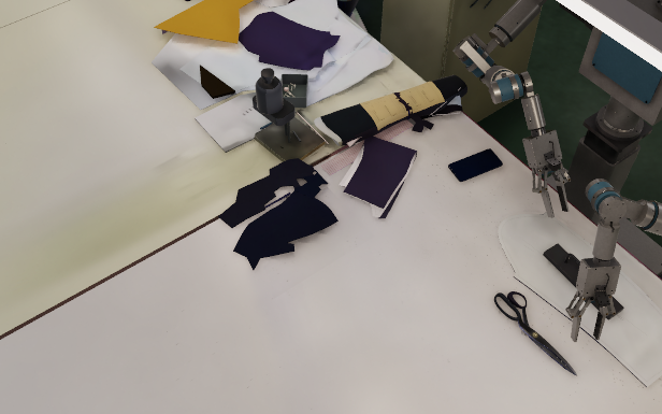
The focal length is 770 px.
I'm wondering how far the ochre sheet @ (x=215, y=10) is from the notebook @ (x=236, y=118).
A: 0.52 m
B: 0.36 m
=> A: 0.52 m
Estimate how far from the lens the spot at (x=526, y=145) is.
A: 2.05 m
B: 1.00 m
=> A: 2.05 m
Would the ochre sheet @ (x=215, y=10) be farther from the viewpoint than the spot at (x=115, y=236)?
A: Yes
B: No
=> A: Yes
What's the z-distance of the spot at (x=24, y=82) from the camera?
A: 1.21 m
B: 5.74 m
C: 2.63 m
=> C: 2.63 m
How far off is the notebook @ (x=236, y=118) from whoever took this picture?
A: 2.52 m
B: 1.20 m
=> A: 2.52 m
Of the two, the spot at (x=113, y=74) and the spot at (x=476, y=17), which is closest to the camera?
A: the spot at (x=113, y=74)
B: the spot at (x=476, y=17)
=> A: the spot at (x=113, y=74)
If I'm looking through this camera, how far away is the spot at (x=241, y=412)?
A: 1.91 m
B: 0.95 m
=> A: 1.91 m
